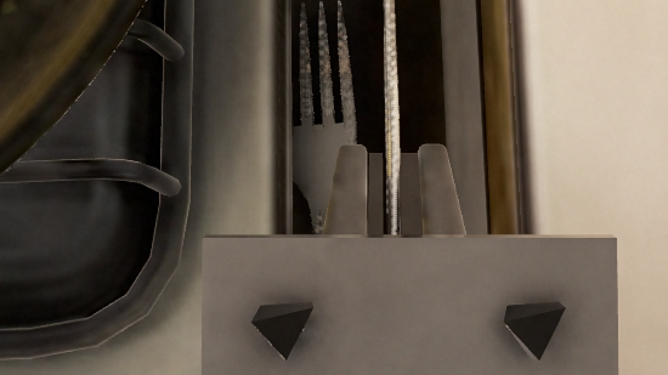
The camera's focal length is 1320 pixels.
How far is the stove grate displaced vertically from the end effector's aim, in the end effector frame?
73 millimetres down
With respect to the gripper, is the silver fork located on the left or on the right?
left
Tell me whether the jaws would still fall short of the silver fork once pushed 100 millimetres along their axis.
yes
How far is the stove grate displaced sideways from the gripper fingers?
64 millimetres left
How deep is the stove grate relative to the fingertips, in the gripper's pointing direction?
89 millimetres
